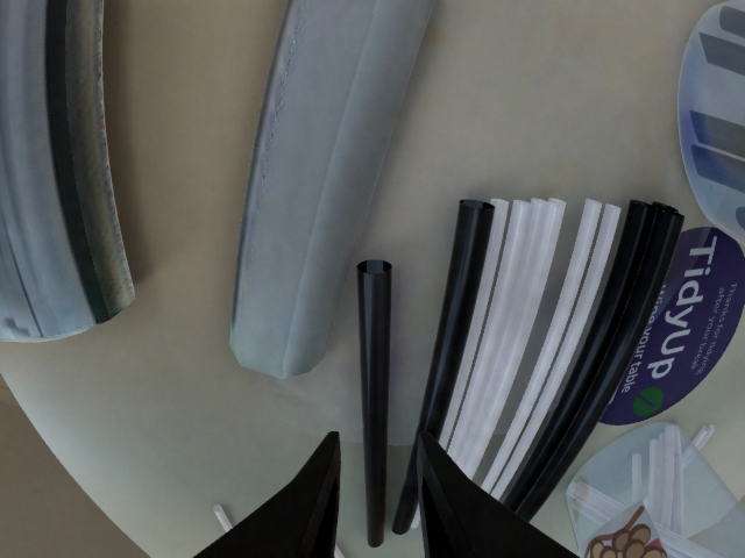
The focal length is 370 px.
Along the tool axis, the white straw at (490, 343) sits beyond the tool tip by 2.8 centimetres.
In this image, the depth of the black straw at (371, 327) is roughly 12.3 centimetres.
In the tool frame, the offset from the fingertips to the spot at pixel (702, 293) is 15.7 centimetres right, 3.9 centimetres up and 3.2 centimetres forward.
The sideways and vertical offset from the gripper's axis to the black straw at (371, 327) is 0.2 centimetres left and 3.3 centimetres up.
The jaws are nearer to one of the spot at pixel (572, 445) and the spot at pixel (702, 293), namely the spot at pixel (572, 445).
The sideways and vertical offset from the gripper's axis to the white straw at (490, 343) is 4.2 centimetres right and 2.2 centimetres up.
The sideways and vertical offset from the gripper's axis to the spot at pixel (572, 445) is 9.0 centimetres right and 3.2 centimetres down.
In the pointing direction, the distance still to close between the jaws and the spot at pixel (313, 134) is 0.8 centimetres.
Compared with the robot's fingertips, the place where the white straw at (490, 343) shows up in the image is higher.
